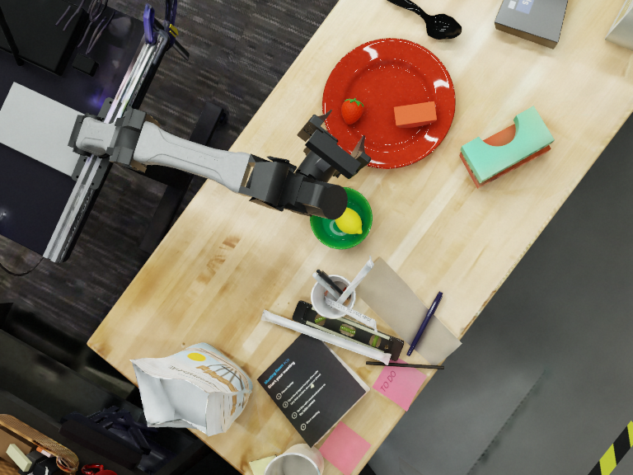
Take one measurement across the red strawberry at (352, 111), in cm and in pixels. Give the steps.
Real size ≈ 4.7 cm
Endpoints: (352, 98), (352, 123)
Size in pixels = 123 - 98 = 25 px
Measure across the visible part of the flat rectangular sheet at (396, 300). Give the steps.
Real size ≈ 8.1 cm
Endpoints: (380, 317), (409, 287)
Size in pixels = sqrt((409 - 380)^2 + (317 - 287)^2) = 42 px
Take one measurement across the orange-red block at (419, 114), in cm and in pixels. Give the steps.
Real size ≈ 7.8 cm
Endpoints: (394, 118), (436, 112)
Size in pixels = sqrt((436 - 394)^2 + (118 - 112)^2) = 42 px
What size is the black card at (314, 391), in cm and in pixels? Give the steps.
Real size ≈ 17.5 cm
Endpoints: (278, 356), (341, 418)
Size in pixels = sqrt((341 - 278)^2 + (418 - 356)^2) = 88 px
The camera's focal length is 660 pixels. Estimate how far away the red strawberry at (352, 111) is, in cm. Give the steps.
Depth = focal length * real size / size in pixels = 660 * 4.7 / 25 = 124.1 cm
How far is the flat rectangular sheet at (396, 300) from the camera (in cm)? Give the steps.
Depth = focal length * real size / size in pixels = 660 * 8.1 / 42 = 127.3 cm
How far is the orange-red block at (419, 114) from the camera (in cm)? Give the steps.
Depth = focal length * real size / size in pixels = 660 * 7.8 / 42 = 122.6 cm
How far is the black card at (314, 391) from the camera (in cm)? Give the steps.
Depth = focal length * real size / size in pixels = 660 * 17.5 / 88 = 131.2 cm
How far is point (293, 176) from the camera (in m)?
1.09
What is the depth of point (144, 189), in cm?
240.2
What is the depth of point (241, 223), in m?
1.34
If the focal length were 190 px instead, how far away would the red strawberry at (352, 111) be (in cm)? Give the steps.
Depth = focal length * real size / size in pixels = 190 * 4.7 / 25 = 35.7 cm
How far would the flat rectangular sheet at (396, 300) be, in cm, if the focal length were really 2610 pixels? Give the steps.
Depth = focal length * real size / size in pixels = 2610 * 8.1 / 42 = 503.4 cm
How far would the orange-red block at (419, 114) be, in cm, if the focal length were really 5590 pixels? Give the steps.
Depth = focal length * real size / size in pixels = 5590 * 7.8 / 42 = 1038.1 cm
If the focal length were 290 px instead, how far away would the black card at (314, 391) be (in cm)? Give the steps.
Depth = focal length * real size / size in pixels = 290 * 17.5 / 88 = 57.7 cm
